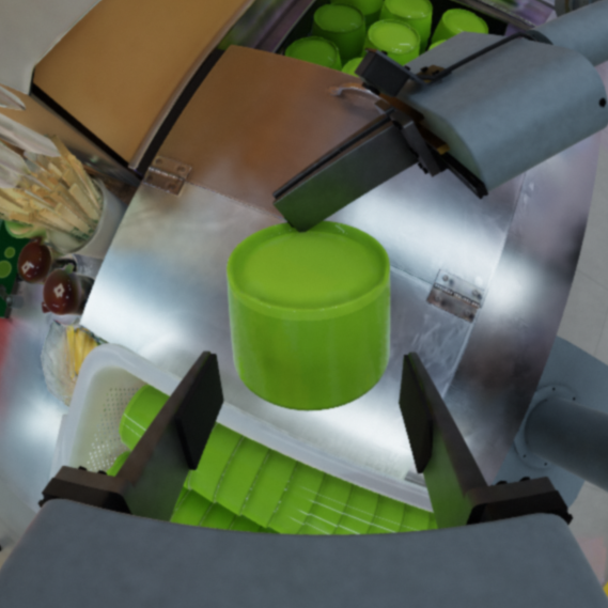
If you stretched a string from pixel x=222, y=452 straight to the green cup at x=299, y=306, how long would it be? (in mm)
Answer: Approx. 272 mm.
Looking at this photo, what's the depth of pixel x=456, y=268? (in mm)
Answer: Approx. 384 mm.
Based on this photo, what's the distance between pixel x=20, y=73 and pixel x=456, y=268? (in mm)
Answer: Approx. 479 mm.
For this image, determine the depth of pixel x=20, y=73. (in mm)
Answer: Approx. 209 mm.
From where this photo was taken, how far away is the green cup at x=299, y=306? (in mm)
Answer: Approx. 183 mm.
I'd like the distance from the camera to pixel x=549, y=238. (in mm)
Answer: Approx. 467 mm.
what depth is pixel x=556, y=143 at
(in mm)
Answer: Approx. 133 mm.
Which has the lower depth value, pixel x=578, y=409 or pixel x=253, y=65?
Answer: Pixel x=253, y=65.
